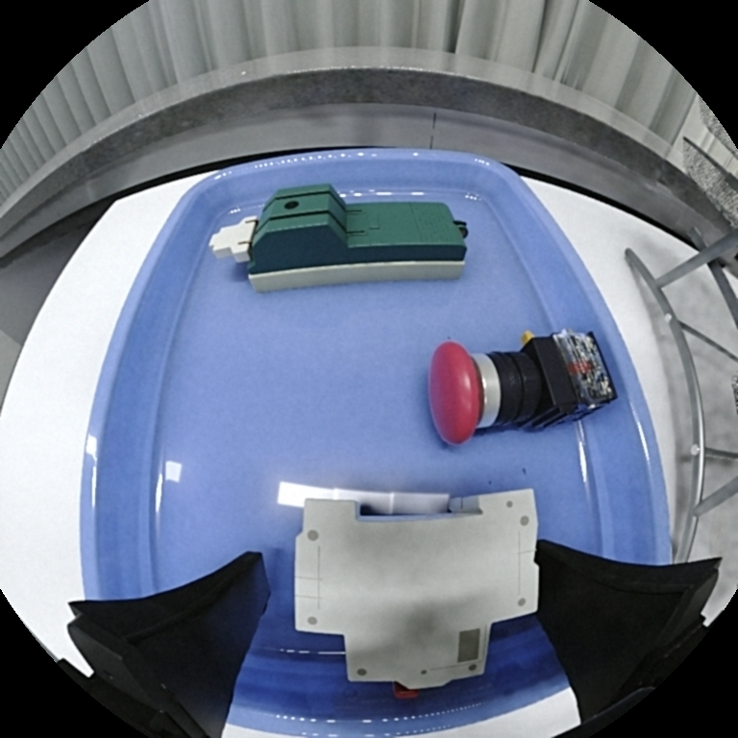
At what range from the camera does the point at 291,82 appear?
16.4cm

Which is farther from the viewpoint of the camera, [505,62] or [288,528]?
[505,62]

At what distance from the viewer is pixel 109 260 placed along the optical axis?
19.0 centimetres

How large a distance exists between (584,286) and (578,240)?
11.8 centimetres

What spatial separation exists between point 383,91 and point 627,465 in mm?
311

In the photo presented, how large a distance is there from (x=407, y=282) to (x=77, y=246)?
0.624 metres

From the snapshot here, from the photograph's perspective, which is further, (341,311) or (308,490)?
(341,311)

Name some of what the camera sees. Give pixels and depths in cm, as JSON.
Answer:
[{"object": "white circuit breaker", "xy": [389, 599], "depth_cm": 6.4}, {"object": "silver mesh rack", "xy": [670, 313], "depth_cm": 13.2}, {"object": "green electrical component", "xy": [294, 239], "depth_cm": 12.7}]

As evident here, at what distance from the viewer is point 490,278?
0.163 m

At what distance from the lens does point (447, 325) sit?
147 mm

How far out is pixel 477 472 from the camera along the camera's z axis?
0.115 meters

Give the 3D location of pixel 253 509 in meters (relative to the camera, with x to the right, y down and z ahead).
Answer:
(-0.049, 0.059, 0.108)

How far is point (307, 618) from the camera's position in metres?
0.061

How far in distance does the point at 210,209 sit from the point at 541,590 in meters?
0.290

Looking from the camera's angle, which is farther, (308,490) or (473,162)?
(473,162)

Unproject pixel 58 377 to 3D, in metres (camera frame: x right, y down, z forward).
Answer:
(-0.241, 0.006, 0.138)

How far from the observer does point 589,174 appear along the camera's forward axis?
0.715ft

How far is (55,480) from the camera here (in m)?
0.105
